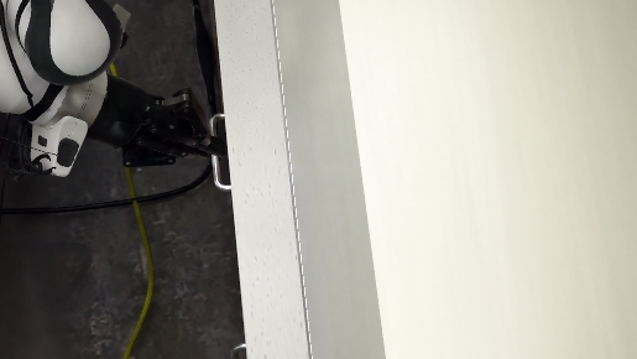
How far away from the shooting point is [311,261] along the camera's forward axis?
5.362ft

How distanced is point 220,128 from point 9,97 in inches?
45.58

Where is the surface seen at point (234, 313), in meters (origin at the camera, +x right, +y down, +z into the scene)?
(-0.122, 0.195, 3.434)

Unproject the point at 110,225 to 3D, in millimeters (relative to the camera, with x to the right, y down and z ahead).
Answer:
(-311, 69, 3529)

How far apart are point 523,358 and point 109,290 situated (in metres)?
2.14

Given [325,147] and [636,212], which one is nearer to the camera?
[636,212]

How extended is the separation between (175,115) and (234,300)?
0.87 metres

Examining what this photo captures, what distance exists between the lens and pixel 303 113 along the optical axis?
1.67 meters

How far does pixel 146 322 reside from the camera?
342.8 centimetres

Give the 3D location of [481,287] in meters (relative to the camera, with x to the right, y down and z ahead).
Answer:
(0.096, 0.064, 1.392)

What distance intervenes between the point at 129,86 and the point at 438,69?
1125mm

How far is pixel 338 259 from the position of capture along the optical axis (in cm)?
152.5

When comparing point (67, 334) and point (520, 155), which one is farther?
point (67, 334)

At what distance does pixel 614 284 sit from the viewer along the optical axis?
139.1 cm

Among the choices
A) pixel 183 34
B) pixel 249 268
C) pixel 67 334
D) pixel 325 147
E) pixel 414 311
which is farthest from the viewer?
pixel 183 34

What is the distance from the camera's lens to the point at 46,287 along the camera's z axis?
346.7 centimetres

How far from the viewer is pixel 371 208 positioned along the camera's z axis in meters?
1.43

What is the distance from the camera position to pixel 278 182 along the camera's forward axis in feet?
8.21

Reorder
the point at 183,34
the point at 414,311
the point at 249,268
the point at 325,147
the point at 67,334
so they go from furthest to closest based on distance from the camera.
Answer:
the point at 183,34 > the point at 67,334 > the point at 249,268 > the point at 325,147 > the point at 414,311

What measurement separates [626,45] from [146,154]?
1237 millimetres

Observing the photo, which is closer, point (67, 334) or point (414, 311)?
point (414, 311)

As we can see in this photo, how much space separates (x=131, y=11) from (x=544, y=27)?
2.31 m

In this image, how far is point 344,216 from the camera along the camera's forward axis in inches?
59.15
